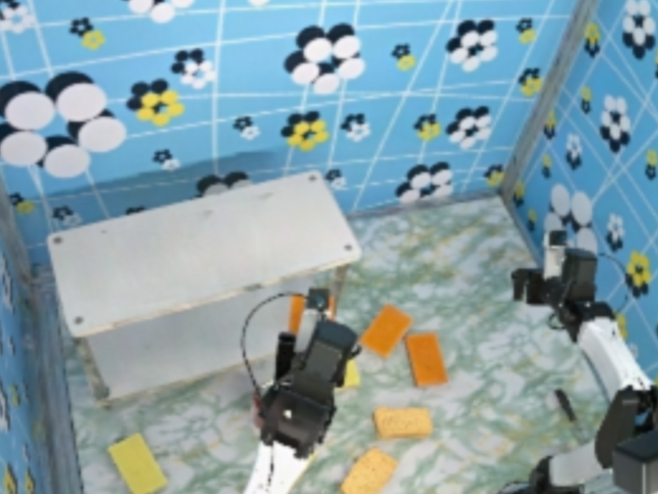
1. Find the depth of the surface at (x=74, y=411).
132 centimetres
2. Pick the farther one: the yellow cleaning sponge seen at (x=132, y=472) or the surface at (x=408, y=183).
the surface at (x=408, y=183)
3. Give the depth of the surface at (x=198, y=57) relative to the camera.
122 centimetres
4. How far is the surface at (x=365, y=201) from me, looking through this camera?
172 centimetres
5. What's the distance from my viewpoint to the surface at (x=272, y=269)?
117 centimetres
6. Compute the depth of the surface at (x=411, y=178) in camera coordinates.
171 centimetres
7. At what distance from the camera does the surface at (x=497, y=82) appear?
152 centimetres
